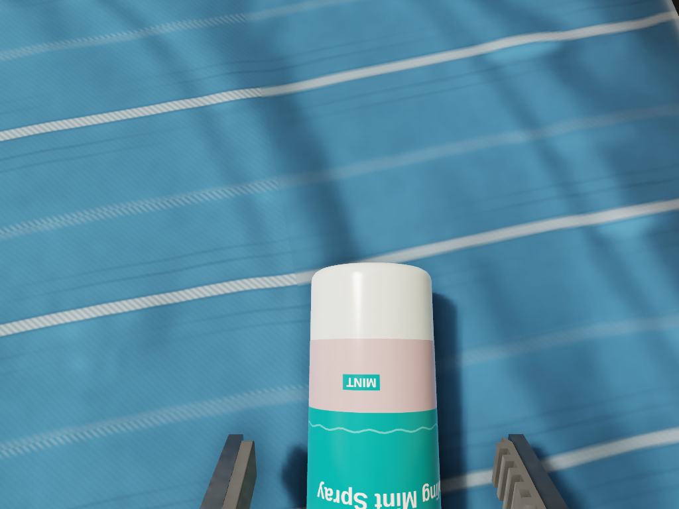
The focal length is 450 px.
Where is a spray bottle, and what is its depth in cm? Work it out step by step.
Location: (364, 408)
Endpoints: (308, 385), (436, 385)
Size in pixels = 436 − 308 = 128 px
Real size ≈ 3.2 cm
Depth = focal length × real size / size in pixels = 450 × 3.2 / 128 = 11.2 cm
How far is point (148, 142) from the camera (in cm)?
15.7
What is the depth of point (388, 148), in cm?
15.5
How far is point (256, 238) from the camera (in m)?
0.15
